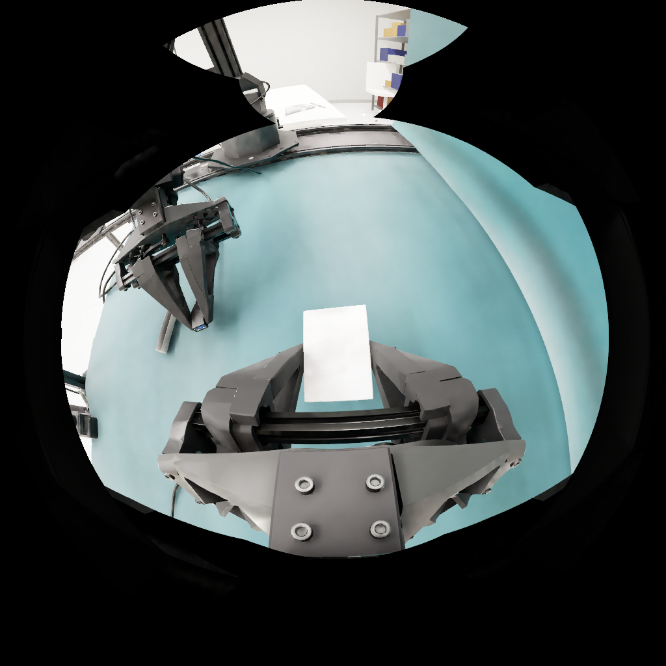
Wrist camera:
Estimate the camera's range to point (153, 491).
17.2 centimeters
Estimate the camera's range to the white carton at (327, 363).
15.1 centimeters
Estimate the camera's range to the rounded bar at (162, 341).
22.9 centimeters
